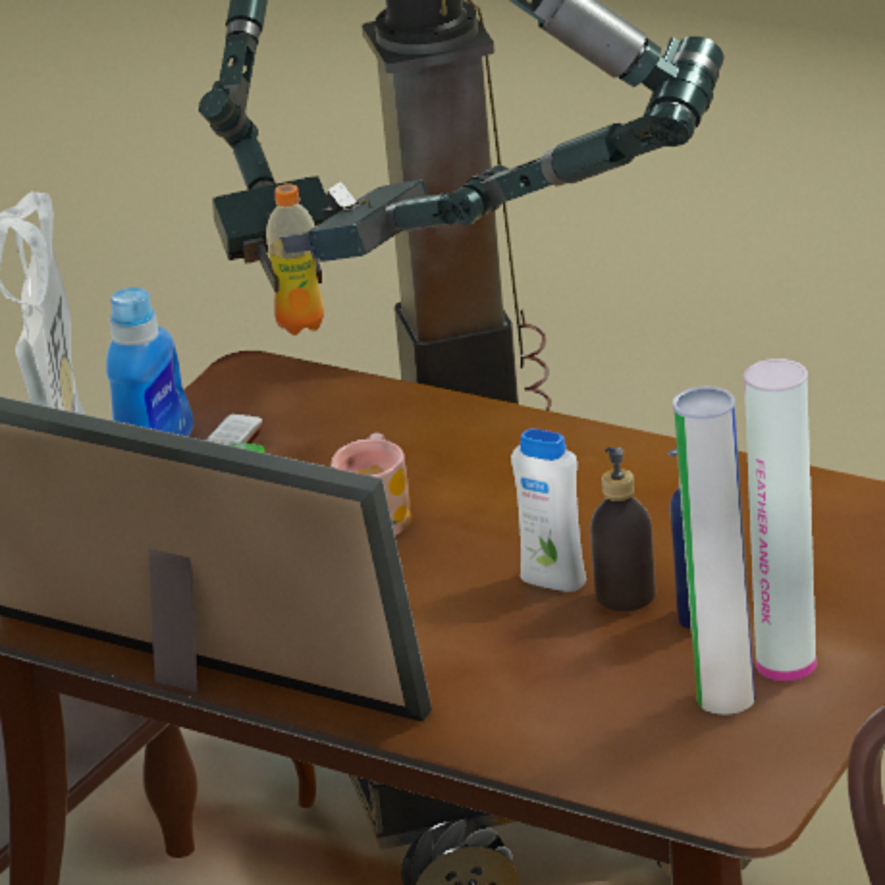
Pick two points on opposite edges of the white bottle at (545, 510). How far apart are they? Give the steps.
Physical span ~ 7.3 cm
Opposite edges: (519, 513), (576, 508)
Span in pixels = sqrt((576 - 519)**2 + (513 - 508)**2) = 57 px
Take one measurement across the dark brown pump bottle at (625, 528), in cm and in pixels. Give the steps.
Physical span ~ 7.3 cm
Opposite edges: (590, 531), (651, 527)
Span in pixels = sqrt((651 - 590)**2 + (531 - 527)**2) = 61 px
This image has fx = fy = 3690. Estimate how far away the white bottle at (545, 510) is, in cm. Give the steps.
Distance = focal length * physical span / span in pixels = 3690 * 7.3 / 57 = 472.6 cm
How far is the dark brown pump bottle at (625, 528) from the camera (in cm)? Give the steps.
Distance = focal length * physical span / span in pixels = 3690 * 7.3 / 61 = 441.6 cm
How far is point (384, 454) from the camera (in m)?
4.753
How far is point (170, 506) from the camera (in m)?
4.352
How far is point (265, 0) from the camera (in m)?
5.215
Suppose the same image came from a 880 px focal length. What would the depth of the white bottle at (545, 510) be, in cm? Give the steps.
Distance = focal length * physical span / span in pixels = 880 * 7.3 / 57 = 112.7 cm
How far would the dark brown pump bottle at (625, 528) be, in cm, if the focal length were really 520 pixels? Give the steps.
Distance = focal length * physical span / span in pixels = 520 * 7.3 / 61 = 62.2 cm
